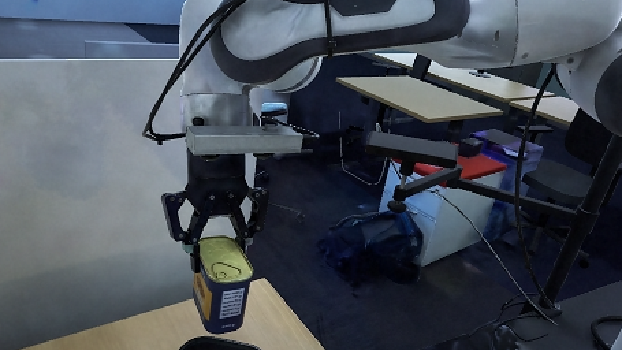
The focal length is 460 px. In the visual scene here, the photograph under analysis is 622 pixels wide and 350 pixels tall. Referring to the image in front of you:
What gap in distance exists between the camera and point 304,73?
1.743 ft

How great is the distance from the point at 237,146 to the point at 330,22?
0.546 ft

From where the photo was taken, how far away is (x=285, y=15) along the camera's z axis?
442mm

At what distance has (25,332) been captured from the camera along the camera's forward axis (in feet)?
2.862

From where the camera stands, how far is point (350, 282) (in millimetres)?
2407

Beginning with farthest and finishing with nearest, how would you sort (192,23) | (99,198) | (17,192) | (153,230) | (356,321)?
(356,321) > (153,230) > (99,198) > (17,192) > (192,23)

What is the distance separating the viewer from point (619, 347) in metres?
0.702

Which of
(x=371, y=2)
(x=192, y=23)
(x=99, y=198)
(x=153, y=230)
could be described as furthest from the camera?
(x=153, y=230)

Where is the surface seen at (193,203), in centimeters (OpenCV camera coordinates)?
(-14.9, 3.5, 57.5)

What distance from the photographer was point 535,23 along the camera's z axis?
0.464m

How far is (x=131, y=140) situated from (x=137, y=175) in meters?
0.075

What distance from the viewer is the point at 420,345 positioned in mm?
2077

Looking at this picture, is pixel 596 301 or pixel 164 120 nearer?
pixel 164 120

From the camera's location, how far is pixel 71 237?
844 millimetres

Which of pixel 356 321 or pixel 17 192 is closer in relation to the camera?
pixel 17 192

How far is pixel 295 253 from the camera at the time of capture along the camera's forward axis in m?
2.565

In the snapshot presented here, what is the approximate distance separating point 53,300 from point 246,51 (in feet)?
2.349

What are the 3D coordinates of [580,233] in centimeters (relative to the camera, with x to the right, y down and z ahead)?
(59.8, 12.9, 104.5)

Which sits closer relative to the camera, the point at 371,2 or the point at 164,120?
the point at 371,2

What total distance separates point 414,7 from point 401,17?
0.016 meters

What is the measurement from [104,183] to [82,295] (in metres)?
0.252

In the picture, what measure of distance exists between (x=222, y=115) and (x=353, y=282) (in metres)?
1.993

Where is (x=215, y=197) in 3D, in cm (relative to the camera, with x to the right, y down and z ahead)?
(-12.2, 2.9, 57.9)
